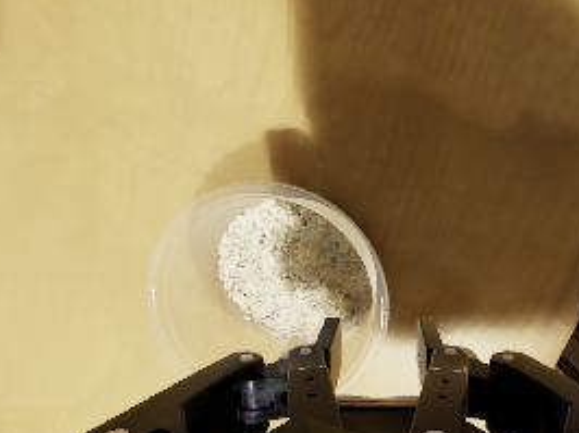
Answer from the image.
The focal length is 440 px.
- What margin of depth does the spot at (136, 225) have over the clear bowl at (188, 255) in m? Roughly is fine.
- 0.07 m
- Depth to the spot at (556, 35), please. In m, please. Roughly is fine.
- 0.26 m
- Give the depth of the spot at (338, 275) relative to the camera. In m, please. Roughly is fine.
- 0.30 m
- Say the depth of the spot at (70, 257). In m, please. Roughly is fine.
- 0.37 m
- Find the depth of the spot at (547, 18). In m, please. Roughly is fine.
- 0.26 m
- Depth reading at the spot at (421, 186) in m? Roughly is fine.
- 0.29 m
